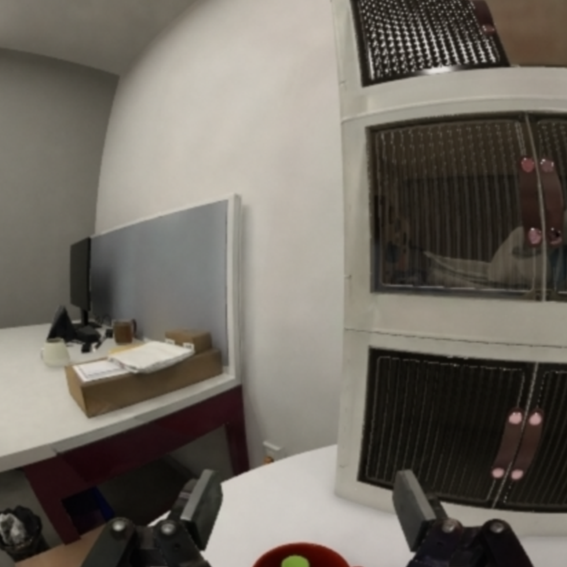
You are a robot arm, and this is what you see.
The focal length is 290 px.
What's the distance to the long carton @ (161, 380) from the camera position?
(A) 151.3 cm
(B) 32.7 cm
(C) 70.3 cm
(D) 325.6 cm
C
The monitor @ (81, 258) — depth?
(A) 65.0 cm
(B) 137.1 cm
(C) 610.5 cm
(D) 289.3 cm
B
Give me the depth of the brown mug @ (125, 333).
(A) 249.4 cm
(B) 117.4 cm
B
From where the camera is, is the cream mug @ (51, 350) the more distant one compared to the white paper packet @ (88, 375)?
(A) Yes
(B) No
A
From the camera, how far is the point at (300, 216)?
(A) 12.9 cm
(B) 76.8 cm
(C) 42.3 cm
(D) 23.3 cm
B
I'd like the distance from the camera to the folded white bag @ (161, 352).
(A) 75.4 cm
(B) 36.5 cm
A
Of the point at (339, 218) and the small carton @ (197, 336), which sits deeper in the scene?
(A) the small carton @ (197, 336)
(B) the point at (339, 218)
A
Estimate the camera's range to the point at (249, 490).
(A) 71.0 cm
(B) 37.7 cm
(C) 133.6 cm
B
